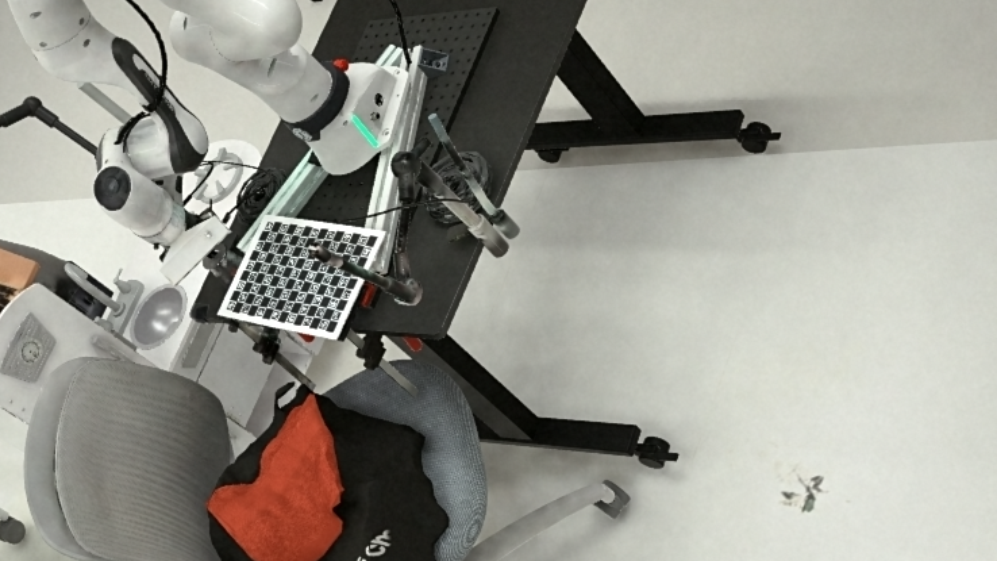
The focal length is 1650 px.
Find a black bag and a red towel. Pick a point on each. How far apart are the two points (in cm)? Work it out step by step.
Black bag: pixel (376, 535), depth ≈ 266.1 cm
Red towel: pixel (293, 480), depth ≈ 274.4 cm
Difference across the image ≈ 15.8 cm
Depth difference = 274.4 - 266.1 = 8.3 cm
Distance = √(difference across the image² + depth difference²) = √(15.8² + 8.3²) = 17.8 cm
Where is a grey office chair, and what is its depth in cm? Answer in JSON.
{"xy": [130, 427], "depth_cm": 290.2}
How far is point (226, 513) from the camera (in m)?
2.756
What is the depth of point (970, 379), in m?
2.897
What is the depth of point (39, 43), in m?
2.527
